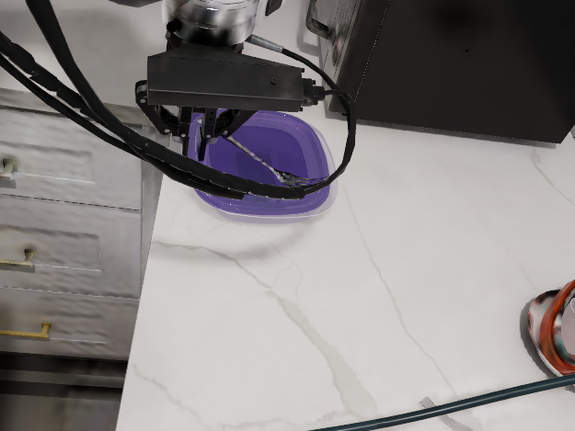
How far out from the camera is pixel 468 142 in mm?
892

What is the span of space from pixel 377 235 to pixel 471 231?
5.32 inches

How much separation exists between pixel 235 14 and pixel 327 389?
14.52 inches

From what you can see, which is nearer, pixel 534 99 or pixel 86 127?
pixel 86 127

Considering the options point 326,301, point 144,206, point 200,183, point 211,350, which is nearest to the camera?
point 200,183

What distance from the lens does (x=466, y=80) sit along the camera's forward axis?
0.79 m

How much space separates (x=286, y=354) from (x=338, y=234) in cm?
17.8

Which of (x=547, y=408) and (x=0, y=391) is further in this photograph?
(x=0, y=391)

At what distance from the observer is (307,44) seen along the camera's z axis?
97.9 cm

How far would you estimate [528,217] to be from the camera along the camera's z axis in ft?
2.66

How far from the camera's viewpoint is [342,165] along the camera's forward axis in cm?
47.2

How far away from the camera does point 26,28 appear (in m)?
0.86

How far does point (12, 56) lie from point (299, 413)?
1.353ft

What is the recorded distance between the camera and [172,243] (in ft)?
2.19

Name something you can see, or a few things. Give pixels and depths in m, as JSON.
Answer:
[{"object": "silver fork", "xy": [286, 178], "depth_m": 0.697}, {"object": "purple plastic container", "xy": [328, 204], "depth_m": 0.690}]

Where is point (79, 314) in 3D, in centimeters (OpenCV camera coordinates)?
(-43.2, 20.6, 123.6)

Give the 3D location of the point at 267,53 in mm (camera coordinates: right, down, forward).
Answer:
(-32, -260, 939)

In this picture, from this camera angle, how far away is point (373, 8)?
0.71 meters
